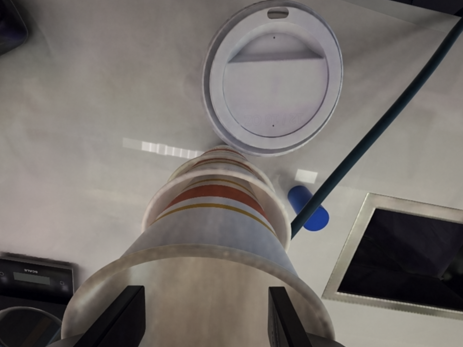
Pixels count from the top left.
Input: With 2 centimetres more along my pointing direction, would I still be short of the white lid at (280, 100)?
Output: yes
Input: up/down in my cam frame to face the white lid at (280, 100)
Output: up
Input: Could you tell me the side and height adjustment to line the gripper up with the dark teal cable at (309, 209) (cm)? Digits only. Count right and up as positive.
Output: 7.3, 2.8
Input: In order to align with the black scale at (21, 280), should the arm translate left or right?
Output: left
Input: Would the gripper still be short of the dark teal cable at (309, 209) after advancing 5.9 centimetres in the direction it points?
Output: yes
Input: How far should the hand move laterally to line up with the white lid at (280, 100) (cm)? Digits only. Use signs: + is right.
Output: 4.0
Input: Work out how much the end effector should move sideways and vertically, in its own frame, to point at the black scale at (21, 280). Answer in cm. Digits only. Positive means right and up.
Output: -29.5, -10.5
